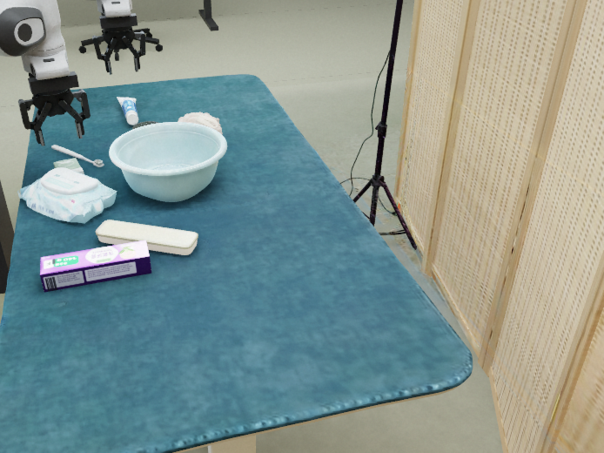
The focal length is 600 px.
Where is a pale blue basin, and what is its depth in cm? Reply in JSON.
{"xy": [172, 165], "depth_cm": 143.6}
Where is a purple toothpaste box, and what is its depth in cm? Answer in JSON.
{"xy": [58, 267], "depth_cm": 103.5}
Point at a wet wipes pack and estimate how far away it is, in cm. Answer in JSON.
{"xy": [79, 192], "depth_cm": 123.3}
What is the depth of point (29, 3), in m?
1.12
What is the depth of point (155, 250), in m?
1.14
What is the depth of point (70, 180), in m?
1.26
